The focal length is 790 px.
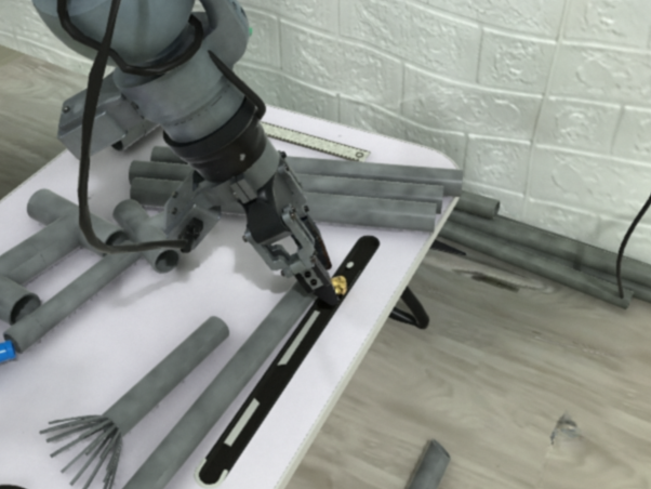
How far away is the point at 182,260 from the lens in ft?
2.337

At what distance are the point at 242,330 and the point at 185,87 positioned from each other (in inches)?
9.10

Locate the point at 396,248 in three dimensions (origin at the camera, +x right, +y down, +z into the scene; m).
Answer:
(0.065, 0.003, 0.720)

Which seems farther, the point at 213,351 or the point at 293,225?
the point at 213,351

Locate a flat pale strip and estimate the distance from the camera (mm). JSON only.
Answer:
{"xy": [303, 140], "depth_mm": 847}

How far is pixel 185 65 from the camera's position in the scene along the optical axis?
0.484m

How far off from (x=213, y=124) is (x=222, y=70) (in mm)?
37

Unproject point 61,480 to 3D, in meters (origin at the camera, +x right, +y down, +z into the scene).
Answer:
(-0.183, 0.164, 0.546)

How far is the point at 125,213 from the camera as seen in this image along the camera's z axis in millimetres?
722

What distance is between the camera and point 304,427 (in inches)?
22.68

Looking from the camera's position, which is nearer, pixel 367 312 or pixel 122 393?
pixel 122 393

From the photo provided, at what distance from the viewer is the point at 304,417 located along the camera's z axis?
0.583 metres

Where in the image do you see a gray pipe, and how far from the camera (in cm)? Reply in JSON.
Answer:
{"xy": [177, 438], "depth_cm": 54.5}

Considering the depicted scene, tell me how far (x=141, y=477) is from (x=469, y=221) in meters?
0.659

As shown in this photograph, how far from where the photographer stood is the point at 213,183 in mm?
560

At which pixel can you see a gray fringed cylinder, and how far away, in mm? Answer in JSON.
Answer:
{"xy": [163, 379], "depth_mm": 576}

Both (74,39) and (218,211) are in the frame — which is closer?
(74,39)

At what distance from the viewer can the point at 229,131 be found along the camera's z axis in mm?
523

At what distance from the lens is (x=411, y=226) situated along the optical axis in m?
0.724

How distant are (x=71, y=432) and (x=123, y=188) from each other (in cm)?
30.9
